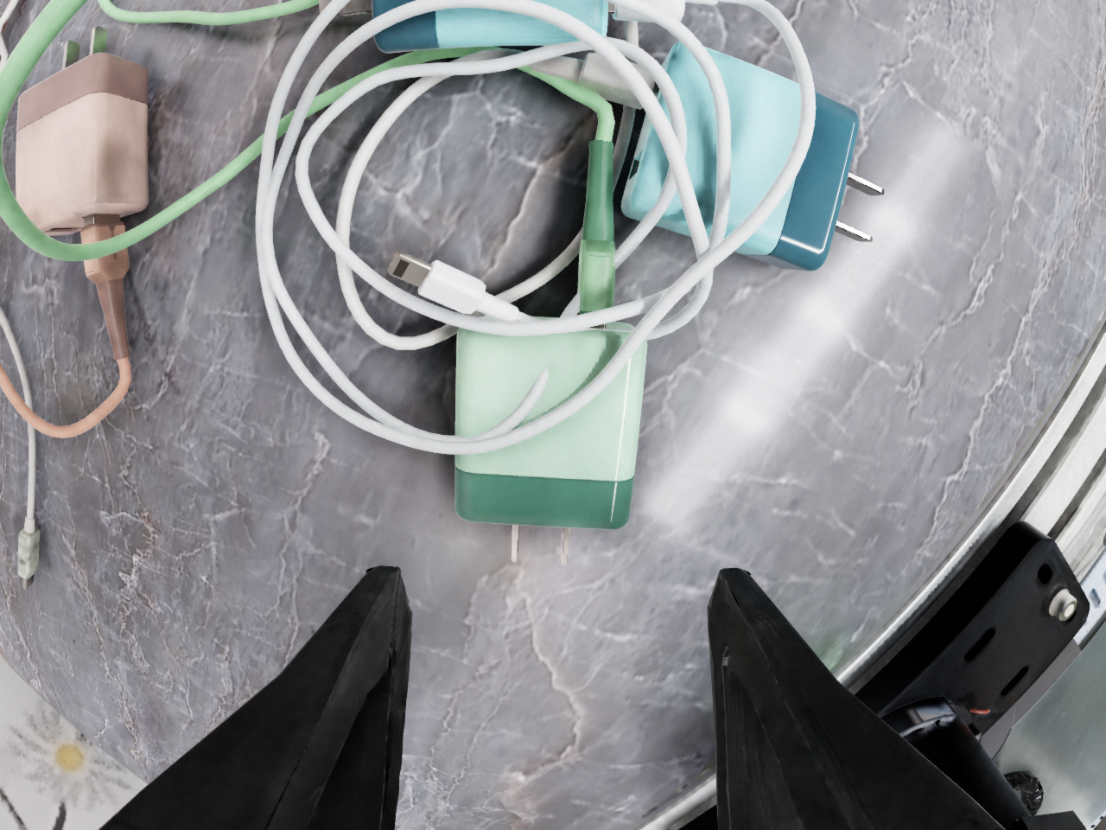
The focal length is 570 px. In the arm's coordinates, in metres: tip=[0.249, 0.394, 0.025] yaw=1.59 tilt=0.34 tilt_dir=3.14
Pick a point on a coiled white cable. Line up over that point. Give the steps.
Coiled white cable: pixel (430, 284)
Where the gripper would land: (559, 527)
Gap right in the image ≈ -0.025 m
Gap up in the image ≈ 0.054 m
Image right, in the arm's axes = (cos(yaw), sin(yaw)) = (cos(1.59), sin(1.59)) = (-0.019, 1.000)
Image up, in the arm's axes = (-sin(yaw), cos(yaw)) = (-1.000, -0.019)
Move = gap right × image right + gap up × image up = -0.025 × (-0.019, 1.000) + 0.054 × (-1.000, -0.019) = (-0.054, -0.026) m
Target = tip + move = (0.249, 0.394) + (-0.054, -0.026) = (0.195, 0.368) m
Length of the move = √((-0.054)² + (-0.026)²) = 0.060 m
Lined up already (within 0.02 m)? 0.060 ≥ 0.02, so no
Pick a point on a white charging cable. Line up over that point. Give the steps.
White charging cable: pixel (356, 171)
Where the gripper would land: (559, 527)
Gap right in the image ≈ -0.043 m
Gap up in the image ≈ 0.079 m
Image right, in the arm's axes = (cos(yaw), sin(yaw)) = (cos(1.59), sin(1.59)) = (-0.019, 1.000)
Image up, in the arm's axes = (-sin(yaw), cos(yaw)) = (-1.000, -0.019)
Move = gap right × image right + gap up × image up = -0.043 × (-0.019, 1.000) + 0.079 × (-1.000, -0.019) = (-0.078, -0.045) m
Target = tip + move = (0.249, 0.394) + (-0.078, -0.045) = (0.171, 0.349) m
Length of the move = √((-0.078)² + (-0.045)²) = 0.090 m
Lined up already (within 0.02 m)? 0.090 ≥ 0.02, so no
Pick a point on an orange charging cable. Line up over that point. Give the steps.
Orange charging cable: pixel (24, 408)
Where the gripper would land: (559, 527)
Gap right in the image ≈ -0.160 m
Gap up in the image ≈ 0.028 m
Image right, in the arm's axes = (cos(yaw), sin(yaw)) = (cos(1.59), sin(1.59)) = (-0.019, 1.000)
Image up, in the arm's axes = (-sin(yaw), cos(yaw)) = (-1.000, -0.019)
Move = gap right × image right + gap up × image up = -0.160 × (-0.019, 1.000) + 0.028 × (-1.000, -0.019) = (-0.025, -0.161) m
Target = tip + move = (0.249, 0.394) + (-0.025, -0.161) = (0.224, 0.233) m
Length of the move = √((-0.025)² + (-0.161)²) = 0.163 m
Lined up already (within 0.02 m)? 0.163 ≥ 0.02, so no
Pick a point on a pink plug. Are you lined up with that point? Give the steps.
Pink plug: pixel (60, 144)
Where the gripper would land: (559, 527)
Gap right in the image ≈ -0.134 m
Gap up in the image ≈ 0.101 m
Image right, in the arm's axes = (cos(yaw), sin(yaw)) = (cos(1.59), sin(1.59)) = (-0.019, 1.000)
Image up, in the arm's axes = (-sin(yaw), cos(yaw)) = (-1.000, -0.019)
Move = gap right × image right + gap up × image up = -0.134 × (-0.019, 1.000) + 0.101 × (-1.000, -0.019) = (-0.098, -0.136) m
Target = tip + move = (0.249, 0.394) + (-0.098, -0.136) = (0.151, 0.258) m
Length of the move = √((-0.098)² + (-0.136)²) = 0.168 m
Lined up (within 0.02 m)? 0.168 ≥ 0.02, so no
